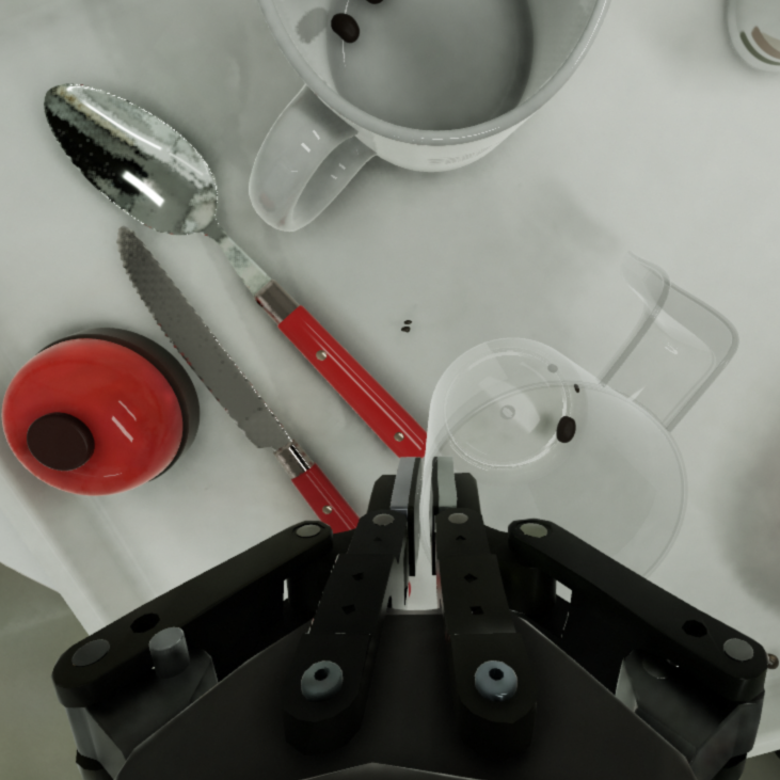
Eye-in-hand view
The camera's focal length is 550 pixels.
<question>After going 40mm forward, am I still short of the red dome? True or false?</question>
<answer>False</answer>
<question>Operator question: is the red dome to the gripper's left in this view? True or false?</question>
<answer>True</answer>
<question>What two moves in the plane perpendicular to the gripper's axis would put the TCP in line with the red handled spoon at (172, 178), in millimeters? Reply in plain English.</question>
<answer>Aligning the claw with the red handled spoon at (172, 178) in gripper coordinates takes 101mm to the left and 97mm up.</answer>
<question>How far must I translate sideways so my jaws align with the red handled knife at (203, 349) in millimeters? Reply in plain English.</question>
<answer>Measured left/right from the fingertips, the red handled knife sits 98mm to the left.</answer>
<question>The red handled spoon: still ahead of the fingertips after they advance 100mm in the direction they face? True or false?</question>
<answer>False</answer>
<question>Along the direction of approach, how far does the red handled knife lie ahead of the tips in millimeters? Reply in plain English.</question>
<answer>Along where the gripper points, the separation between its tips and the red handled knife is 65mm.</answer>
